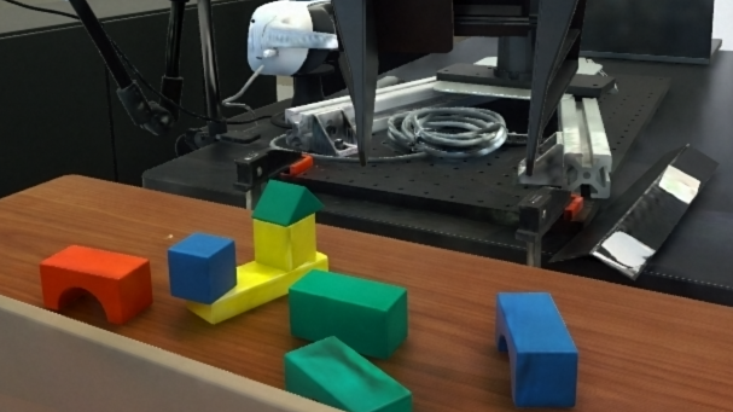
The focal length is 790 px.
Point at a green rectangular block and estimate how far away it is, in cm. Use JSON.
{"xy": [358, 301], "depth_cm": 41.8}
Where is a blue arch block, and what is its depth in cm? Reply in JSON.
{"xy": [518, 335], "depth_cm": 38.1}
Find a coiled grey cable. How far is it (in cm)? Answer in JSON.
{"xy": [496, 132], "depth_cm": 82.0}
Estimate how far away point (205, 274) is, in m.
0.443
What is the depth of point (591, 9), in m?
1.341
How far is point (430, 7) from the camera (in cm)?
40.0
